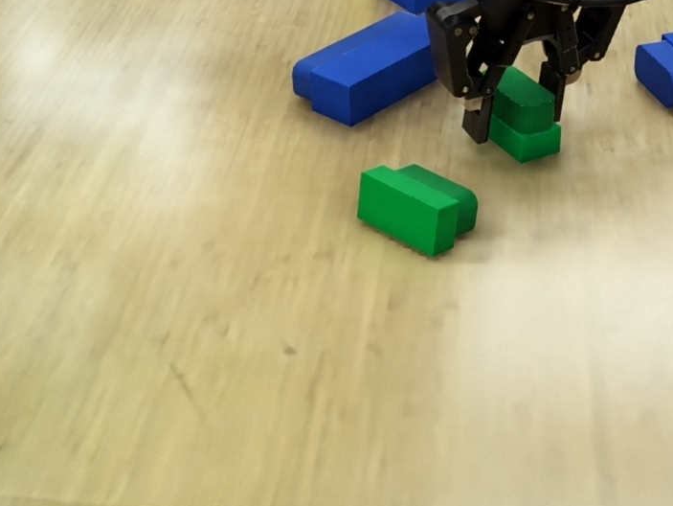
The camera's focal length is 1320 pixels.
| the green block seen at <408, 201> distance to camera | 774mm. |
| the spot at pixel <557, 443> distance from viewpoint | 644mm. |
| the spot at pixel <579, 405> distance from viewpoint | 666mm. |
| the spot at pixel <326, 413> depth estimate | 669mm. |
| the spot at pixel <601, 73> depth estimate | 965mm. |
